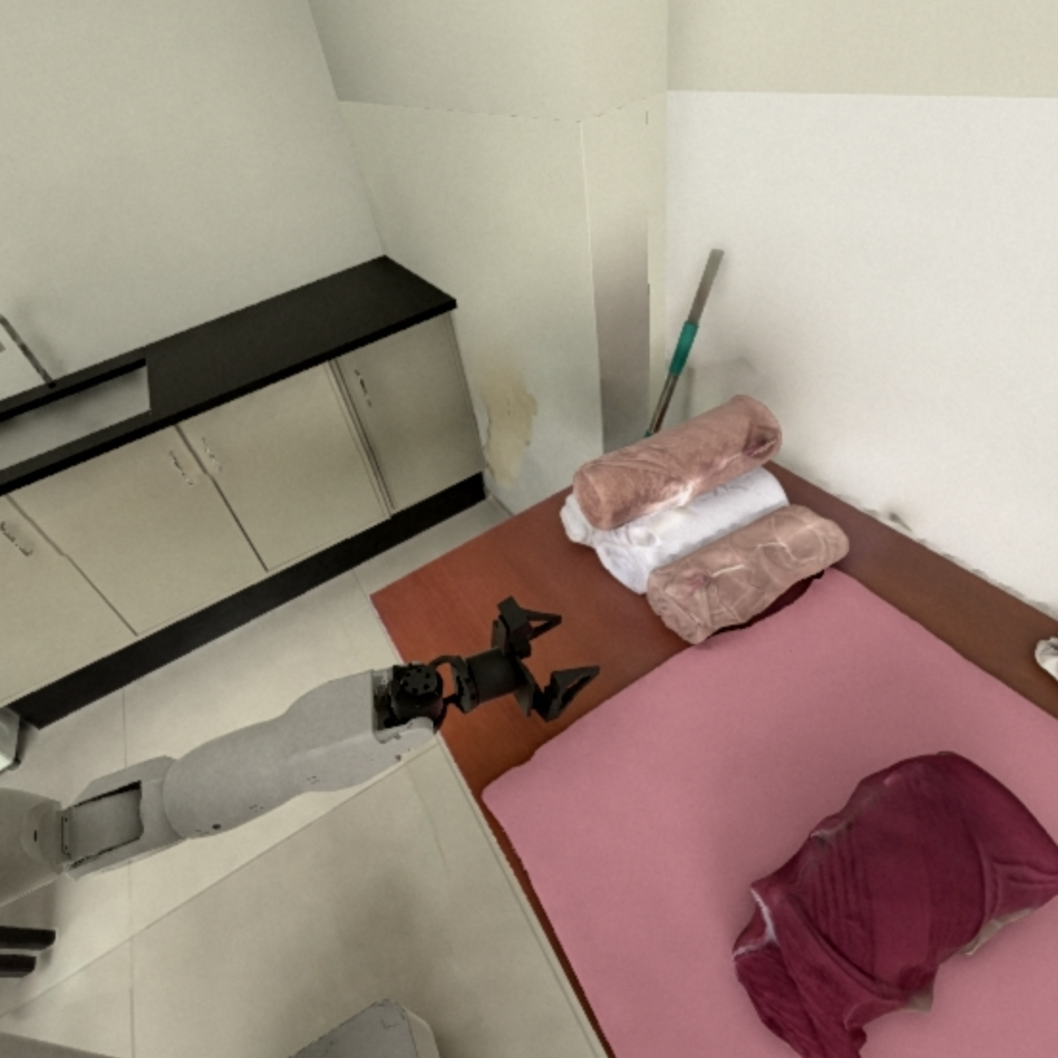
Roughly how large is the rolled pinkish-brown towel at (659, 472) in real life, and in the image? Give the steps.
Actual size ~ 34.0 cm
Opposite edges: (580, 507), (778, 420)
Size in pixels = sqrt((778 - 580)**2 + (507 - 420)**2) = 216 px
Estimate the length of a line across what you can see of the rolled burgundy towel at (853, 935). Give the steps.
Actual size ~ 32.3 cm
Opposite edges: (761, 1019), (1011, 792)
Size in pixels = sqrt((1011 - 761)**2 + (1019 - 792)**2) = 338 px
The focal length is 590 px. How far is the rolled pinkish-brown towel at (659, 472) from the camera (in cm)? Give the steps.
Distance = focal length * actual size / size in pixels = 590 * 34.0 / 216 = 92.9 cm
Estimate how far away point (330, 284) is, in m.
2.104
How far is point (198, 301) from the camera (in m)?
2.051
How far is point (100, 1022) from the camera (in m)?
1.344
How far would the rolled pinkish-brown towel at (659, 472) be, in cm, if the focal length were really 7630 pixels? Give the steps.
Distance = focal length * actual size / size in pixels = 7630 * 34.0 / 216 = 1201.0 cm
